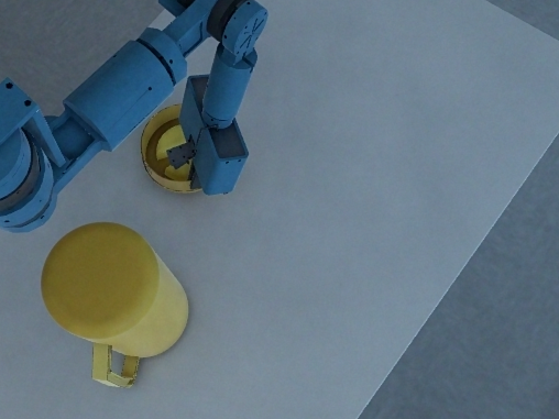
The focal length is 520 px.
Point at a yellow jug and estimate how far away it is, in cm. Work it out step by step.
Location: (133, 288)
Endpoints: (68, 330), (166, 265)
Size in pixels = sqrt((166 - 68)**2 + (330 - 265)**2) = 118 px
Physical size ~ 14.2 cm
Depth = focal length * physical size / size in pixels = 520 * 14.2 / 118 = 62.6 cm
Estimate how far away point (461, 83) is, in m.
0.894
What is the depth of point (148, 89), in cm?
51.5
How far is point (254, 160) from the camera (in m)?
0.882
